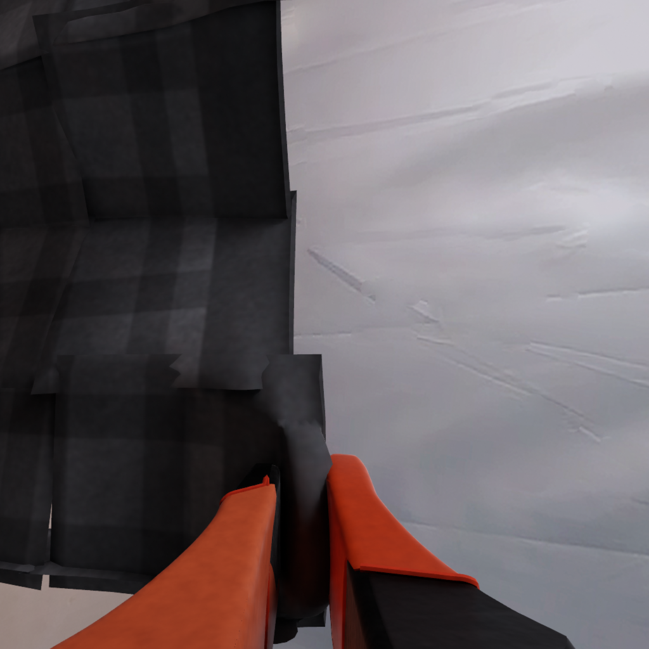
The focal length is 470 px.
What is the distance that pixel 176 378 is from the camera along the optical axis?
14.2 cm

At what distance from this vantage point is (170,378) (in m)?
0.14

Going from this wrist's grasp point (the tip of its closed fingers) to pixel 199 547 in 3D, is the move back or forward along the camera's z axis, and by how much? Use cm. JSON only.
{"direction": "back", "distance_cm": 3.9}

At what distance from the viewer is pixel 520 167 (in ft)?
1.87

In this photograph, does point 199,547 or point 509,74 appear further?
point 509,74

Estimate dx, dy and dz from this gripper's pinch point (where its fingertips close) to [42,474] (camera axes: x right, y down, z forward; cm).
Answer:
(-8.4, 0.5, 3.3)

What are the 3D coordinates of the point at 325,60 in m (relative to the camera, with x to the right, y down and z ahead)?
(0.001, -0.381, 0.681)

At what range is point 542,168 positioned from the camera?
56.1 cm

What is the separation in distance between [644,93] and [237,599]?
0.66m

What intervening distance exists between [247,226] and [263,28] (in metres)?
0.06

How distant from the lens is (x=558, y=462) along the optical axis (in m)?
0.54

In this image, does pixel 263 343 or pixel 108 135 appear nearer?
pixel 263 343

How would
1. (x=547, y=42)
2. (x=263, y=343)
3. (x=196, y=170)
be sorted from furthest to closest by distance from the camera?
1. (x=547, y=42)
2. (x=196, y=170)
3. (x=263, y=343)

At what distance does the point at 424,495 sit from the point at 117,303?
20.82 inches

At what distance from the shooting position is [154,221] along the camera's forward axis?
173 millimetres

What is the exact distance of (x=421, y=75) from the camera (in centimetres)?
62.3

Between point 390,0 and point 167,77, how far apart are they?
24.69 inches

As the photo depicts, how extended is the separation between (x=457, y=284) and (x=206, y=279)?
48.1cm

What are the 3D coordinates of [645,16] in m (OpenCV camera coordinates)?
(0.359, -0.344, 0.528)

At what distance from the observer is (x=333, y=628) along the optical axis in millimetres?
94

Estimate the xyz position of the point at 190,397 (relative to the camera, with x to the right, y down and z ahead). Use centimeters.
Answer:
(-4.0, 2.1, 13.9)

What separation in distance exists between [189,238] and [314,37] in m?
0.65

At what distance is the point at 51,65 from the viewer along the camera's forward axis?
0.16m

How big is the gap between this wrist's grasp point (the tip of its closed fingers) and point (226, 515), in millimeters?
33

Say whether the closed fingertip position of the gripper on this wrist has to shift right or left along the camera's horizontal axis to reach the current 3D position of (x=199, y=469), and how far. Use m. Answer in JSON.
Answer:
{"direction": "left", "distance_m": 0.031}

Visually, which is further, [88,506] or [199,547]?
[88,506]

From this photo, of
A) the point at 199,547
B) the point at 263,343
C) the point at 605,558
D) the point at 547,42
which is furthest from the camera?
the point at 547,42
